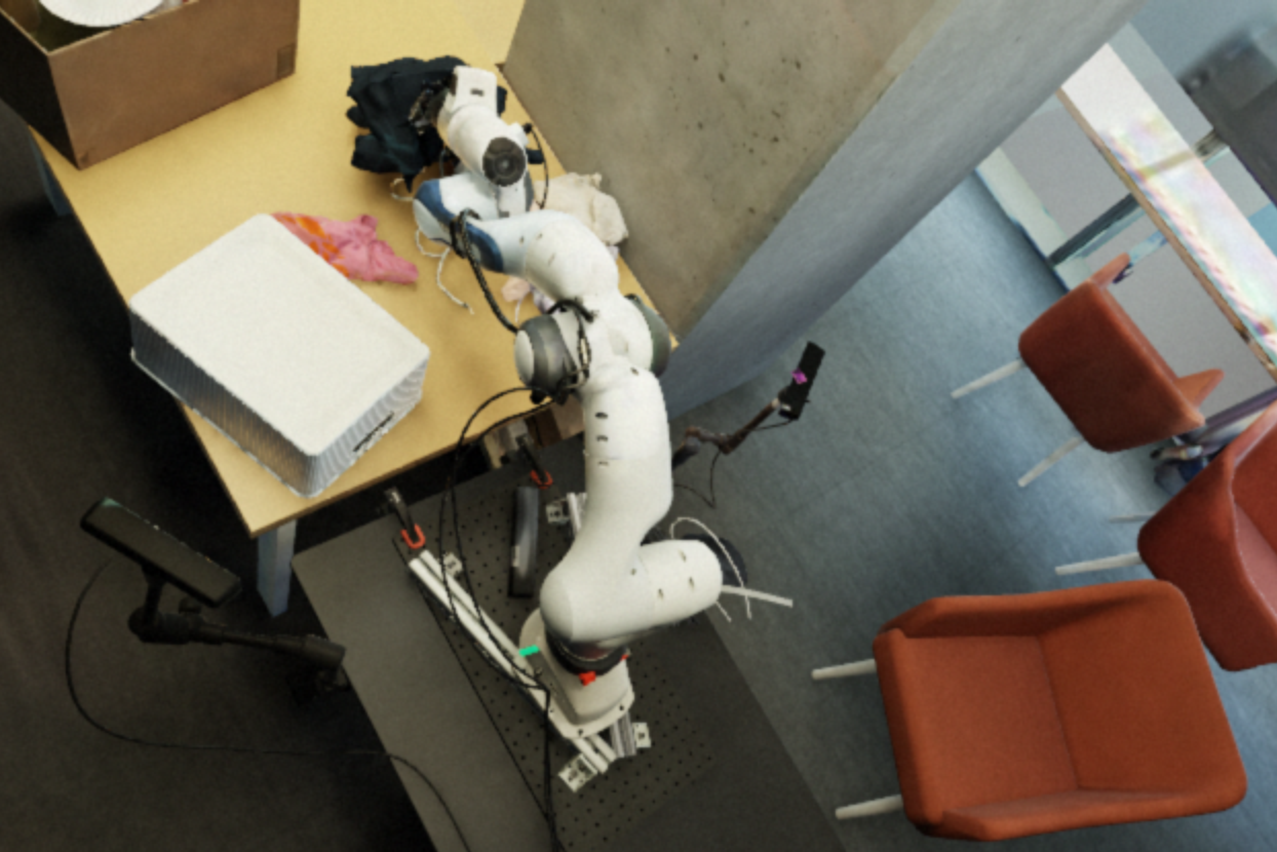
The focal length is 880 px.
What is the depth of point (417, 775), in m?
1.351
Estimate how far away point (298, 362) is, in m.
1.383
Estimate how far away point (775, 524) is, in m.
2.698
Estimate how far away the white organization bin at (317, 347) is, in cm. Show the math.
Real span ≈ 31.9 cm
Opposite edges: (211, 425), (338, 273)
Span in the image = √((338 − 211)² + (425 − 273)²) = 198 px
Depth = focal length × real span / span in the image = 880 × 31.9 / 198 = 141.8 cm
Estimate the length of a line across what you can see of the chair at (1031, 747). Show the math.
Real span ≈ 52.9 cm
Opposite edges: (1012, 595), (1043, 833)
Span in the image = √((1043 − 1012)² + (833 − 595)²) = 240 px
